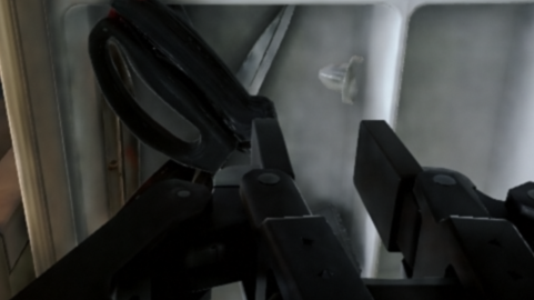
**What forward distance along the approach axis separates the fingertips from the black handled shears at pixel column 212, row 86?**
13.4 cm

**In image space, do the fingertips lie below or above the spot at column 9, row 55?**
below

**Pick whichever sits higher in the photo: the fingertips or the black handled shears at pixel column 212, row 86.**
the black handled shears at pixel column 212, row 86

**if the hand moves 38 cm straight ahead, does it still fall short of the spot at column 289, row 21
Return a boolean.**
false

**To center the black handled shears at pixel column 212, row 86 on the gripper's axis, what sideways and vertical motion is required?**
left by 3.0 cm; down by 2.5 cm

